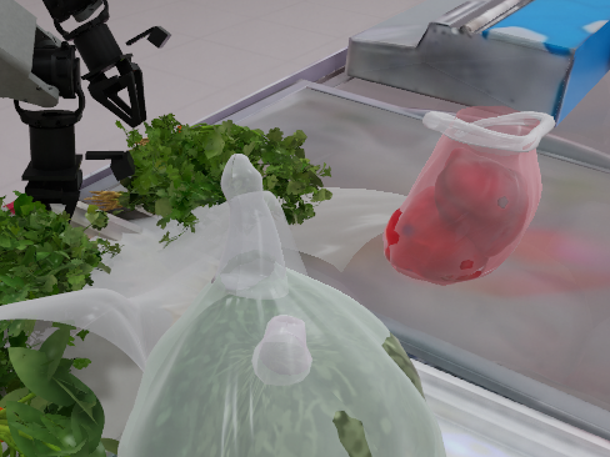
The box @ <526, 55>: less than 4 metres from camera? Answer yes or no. Yes
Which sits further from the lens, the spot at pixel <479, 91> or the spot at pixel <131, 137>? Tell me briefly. The spot at pixel <479, 91> is deeper.
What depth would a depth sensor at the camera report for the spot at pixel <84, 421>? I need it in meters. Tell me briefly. 0.670 metres, roughly.
